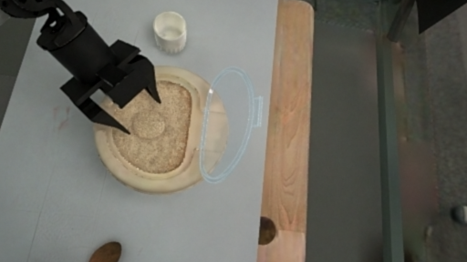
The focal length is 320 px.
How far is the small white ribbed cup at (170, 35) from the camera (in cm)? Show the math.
True size: about 8.5 cm
Edges: (170, 11), (170, 53)
Size in the image = 53 - 11 = 42 px
Depth = focal length * true size / size in the image = 320 * 8.5 / 42 = 64.8 cm
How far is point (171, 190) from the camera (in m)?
0.461
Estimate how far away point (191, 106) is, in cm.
50.2
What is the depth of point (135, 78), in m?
0.341
